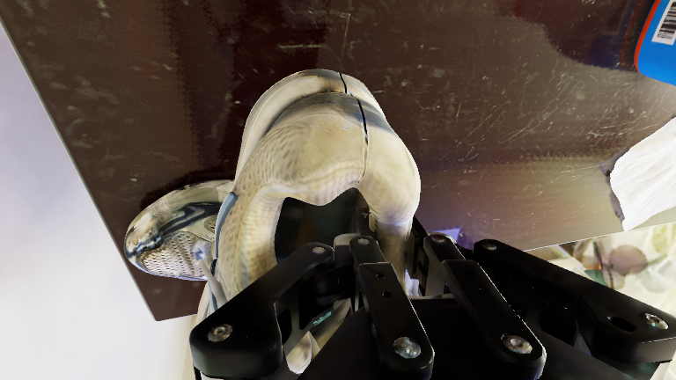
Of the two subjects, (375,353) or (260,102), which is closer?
(375,353)

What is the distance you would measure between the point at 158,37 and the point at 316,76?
152mm

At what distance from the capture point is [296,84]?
15.7 cm

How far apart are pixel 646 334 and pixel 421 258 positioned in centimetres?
6.9

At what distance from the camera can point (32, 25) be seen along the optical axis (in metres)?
0.213

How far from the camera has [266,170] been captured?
0.112m

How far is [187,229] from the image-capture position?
273 mm

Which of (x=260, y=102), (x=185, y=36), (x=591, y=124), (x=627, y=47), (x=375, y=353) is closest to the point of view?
(x=375, y=353)

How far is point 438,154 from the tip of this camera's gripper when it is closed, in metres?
0.215

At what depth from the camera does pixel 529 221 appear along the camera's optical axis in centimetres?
46.7

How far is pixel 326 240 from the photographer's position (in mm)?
192

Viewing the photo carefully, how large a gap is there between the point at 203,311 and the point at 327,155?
0.522 ft

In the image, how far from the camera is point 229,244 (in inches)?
5.03

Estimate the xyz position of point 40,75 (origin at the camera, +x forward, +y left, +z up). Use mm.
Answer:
(229, 216, 84)

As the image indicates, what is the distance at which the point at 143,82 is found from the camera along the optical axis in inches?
9.75

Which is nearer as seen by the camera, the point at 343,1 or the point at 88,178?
the point at 343,1

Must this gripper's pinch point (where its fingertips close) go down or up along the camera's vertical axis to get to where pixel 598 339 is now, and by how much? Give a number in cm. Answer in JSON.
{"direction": "down", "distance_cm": 2.1}

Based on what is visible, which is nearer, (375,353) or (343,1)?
(375,353)

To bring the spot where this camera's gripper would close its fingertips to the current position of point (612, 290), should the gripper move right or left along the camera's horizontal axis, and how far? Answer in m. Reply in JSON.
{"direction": "right", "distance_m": 0.061}

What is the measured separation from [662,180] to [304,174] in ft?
2.103

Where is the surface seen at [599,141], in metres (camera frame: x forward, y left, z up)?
(0.411, -0.342, 0.064)

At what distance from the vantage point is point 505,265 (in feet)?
0.375

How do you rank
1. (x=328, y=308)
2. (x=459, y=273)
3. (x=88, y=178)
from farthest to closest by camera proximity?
1. (x=88, y=178)
2. (x=328, y=308)
3. (x=459, y=273)

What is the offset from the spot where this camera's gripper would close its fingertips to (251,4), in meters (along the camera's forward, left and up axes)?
(0.064, 0.089, 0.158)

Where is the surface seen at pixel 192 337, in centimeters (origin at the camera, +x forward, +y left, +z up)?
(7.9, 3.7, -3.7)

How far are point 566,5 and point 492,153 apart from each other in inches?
6.14
